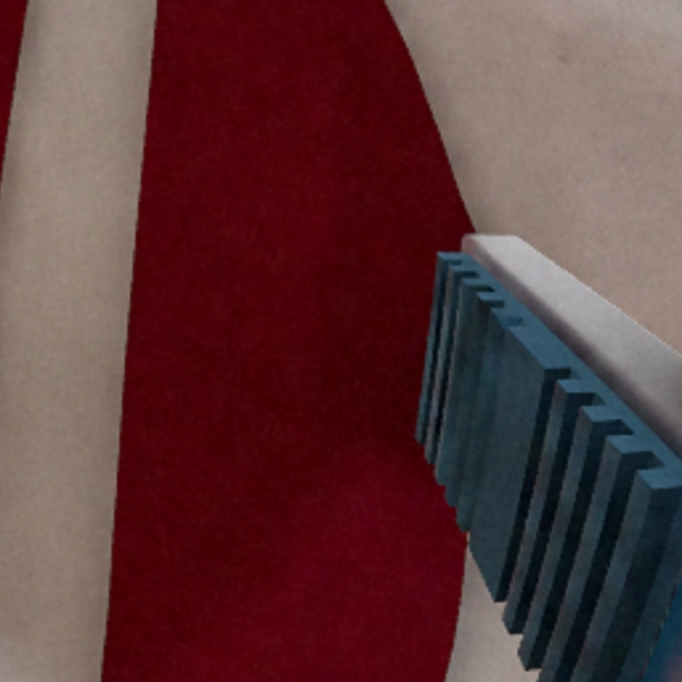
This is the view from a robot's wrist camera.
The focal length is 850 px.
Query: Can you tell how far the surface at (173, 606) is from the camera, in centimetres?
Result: 12.9 cm
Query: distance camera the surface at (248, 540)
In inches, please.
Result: 5.2 in
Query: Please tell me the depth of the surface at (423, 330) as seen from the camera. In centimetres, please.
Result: 14.0 cm
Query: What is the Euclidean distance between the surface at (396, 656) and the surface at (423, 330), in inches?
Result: 2.1 in
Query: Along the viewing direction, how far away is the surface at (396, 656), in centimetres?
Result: 13.2 cm
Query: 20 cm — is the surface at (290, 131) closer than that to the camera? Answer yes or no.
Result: Yes
